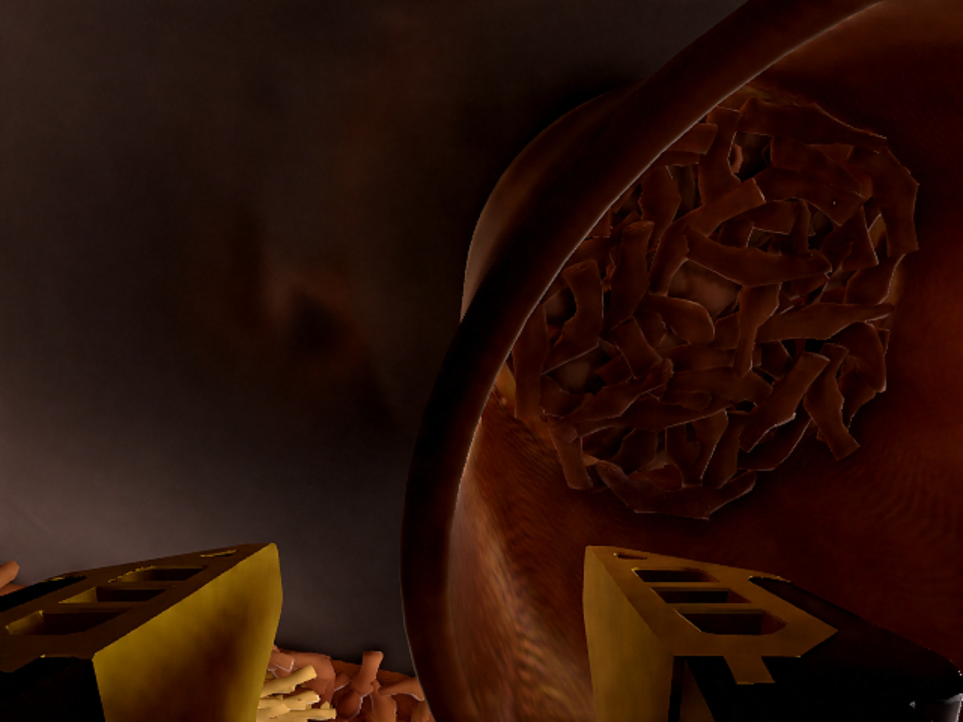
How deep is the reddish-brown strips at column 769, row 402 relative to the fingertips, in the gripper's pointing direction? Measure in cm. 16.9 centimeters
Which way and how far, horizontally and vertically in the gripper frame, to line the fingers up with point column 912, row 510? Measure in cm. 19.3 centimeters right / 6.1 centimeters down
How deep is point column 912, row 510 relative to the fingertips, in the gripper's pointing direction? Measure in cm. 14.2 centimeters
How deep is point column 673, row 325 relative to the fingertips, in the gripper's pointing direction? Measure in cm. 16.3 centimeters
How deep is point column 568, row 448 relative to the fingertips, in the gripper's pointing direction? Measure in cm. 17.0 centimeters
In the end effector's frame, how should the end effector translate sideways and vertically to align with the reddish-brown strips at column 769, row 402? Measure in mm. 139 millimeters right / 21 millimeters down
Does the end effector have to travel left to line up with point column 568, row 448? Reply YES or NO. NO
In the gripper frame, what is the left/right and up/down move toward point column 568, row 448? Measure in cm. 4.9 centimeters right / 4.4 centimeters down
